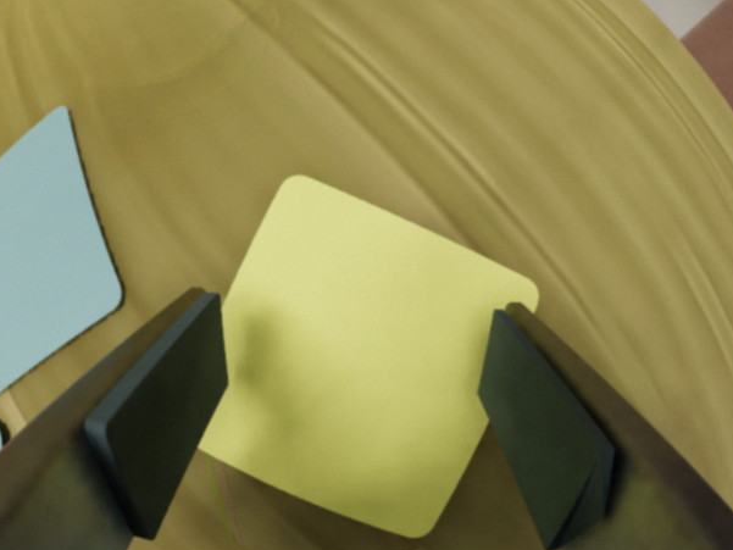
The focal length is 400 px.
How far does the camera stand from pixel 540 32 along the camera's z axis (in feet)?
0.366

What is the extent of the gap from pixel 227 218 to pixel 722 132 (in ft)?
0.643

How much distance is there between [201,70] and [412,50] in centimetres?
6.6

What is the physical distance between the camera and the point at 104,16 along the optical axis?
0.106 m

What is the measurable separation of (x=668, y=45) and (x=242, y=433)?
0.714ft

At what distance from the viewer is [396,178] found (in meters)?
0.103

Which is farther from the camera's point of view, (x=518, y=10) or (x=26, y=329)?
(x=518, y=10)

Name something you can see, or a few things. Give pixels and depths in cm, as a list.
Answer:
- blue card [26, 292]: 9.2 cm

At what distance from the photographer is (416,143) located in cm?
10.4

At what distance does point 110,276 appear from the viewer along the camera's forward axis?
9.4 cm

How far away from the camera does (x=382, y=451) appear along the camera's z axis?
0.093 metres

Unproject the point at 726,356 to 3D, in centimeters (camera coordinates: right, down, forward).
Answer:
(13.4, 3.1, 10.2)

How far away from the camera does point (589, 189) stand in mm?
105

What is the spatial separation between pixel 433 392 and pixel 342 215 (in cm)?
5.0

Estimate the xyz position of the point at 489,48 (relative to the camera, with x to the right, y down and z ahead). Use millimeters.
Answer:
(40, -73, 109)

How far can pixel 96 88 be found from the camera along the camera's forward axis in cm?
10.2
